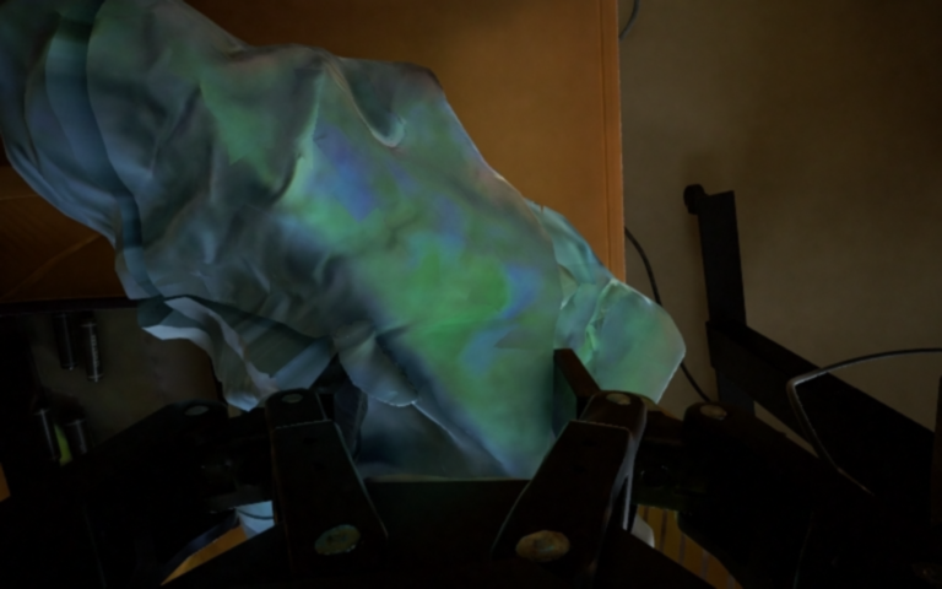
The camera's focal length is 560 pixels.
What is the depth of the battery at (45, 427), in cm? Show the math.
True size ≈ 4.4 cm
Edges: (40, 406), (54, 461)
Apparent size = sqrt((54 - 40)^2 + (461 - 406)^2) = 57 px
Depth = focal length * true size / apparent size = 560 * 4.4 / 57 = 43.2 cm
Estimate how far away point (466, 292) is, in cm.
15.2
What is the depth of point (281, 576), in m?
0.072
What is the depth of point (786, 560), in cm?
9.7
